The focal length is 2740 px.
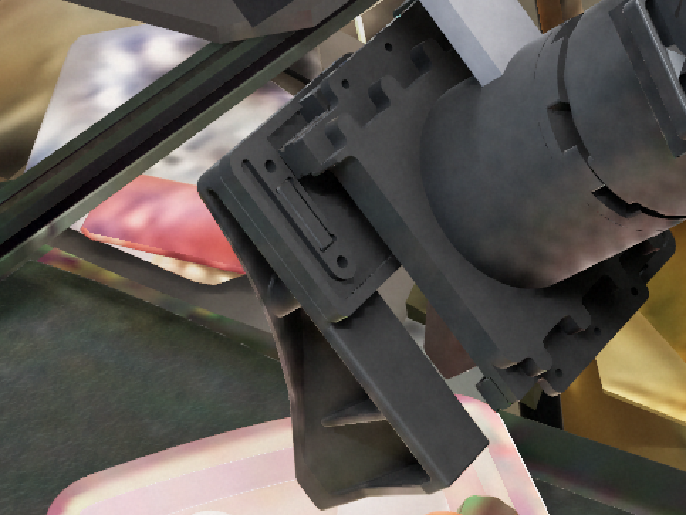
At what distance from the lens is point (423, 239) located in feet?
2.235

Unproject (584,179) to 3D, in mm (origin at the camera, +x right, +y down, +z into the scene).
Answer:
(57, -19, 649)

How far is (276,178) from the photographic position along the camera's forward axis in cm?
68.2

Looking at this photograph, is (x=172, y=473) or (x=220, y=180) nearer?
(x=220, y=180)

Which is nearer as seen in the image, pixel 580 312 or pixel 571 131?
pixel 571 131

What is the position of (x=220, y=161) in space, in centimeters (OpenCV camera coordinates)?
(-3.0, -2.4, 67.9)

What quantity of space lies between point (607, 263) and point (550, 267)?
0.128 feet

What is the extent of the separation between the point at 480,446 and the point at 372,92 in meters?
0.095

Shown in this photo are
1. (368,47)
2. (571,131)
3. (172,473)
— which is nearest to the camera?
(571,131)

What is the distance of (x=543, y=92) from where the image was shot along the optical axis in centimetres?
65.3

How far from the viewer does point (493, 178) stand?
66.8 cm

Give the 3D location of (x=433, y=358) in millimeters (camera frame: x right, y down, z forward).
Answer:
(27, 30, 806)

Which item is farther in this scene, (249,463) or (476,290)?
(249,463)

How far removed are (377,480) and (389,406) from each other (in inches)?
2.00

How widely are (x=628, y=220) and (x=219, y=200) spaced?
10.4 cm

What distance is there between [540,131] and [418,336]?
0.696 m

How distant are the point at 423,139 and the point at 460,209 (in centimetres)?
2.3

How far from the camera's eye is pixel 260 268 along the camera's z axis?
69.7 centimetres

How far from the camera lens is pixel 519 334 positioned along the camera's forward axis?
69.0 cm

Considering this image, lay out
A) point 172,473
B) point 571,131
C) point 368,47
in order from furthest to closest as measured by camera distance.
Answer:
point 172,473 > point 368,47 > point 571,131

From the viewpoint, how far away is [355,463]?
0.739m

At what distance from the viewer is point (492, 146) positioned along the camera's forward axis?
667 millimetres

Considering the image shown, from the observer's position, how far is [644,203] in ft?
2.127
